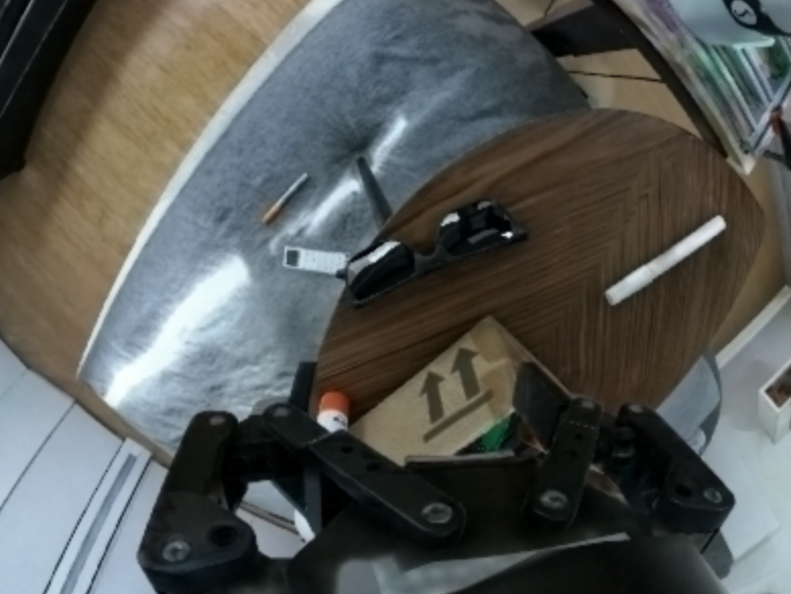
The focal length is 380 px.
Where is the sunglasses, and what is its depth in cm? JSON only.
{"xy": [476, 228], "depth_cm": 25.1}
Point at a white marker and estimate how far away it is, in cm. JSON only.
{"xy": [667, 261], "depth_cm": 25.7}
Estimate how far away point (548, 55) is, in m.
0.610
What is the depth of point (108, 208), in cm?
123.0
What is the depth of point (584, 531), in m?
0.063
